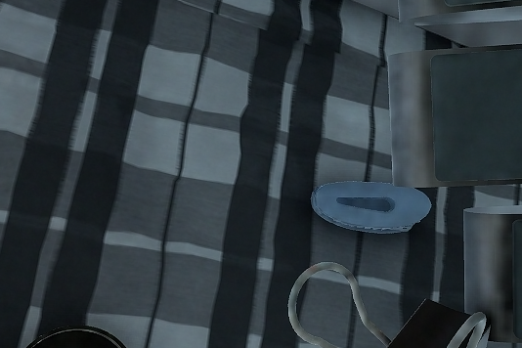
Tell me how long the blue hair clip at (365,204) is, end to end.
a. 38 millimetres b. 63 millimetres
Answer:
a
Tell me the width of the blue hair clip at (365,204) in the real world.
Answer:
17 millimetres
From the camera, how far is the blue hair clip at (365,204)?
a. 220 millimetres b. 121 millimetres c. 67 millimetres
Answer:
a
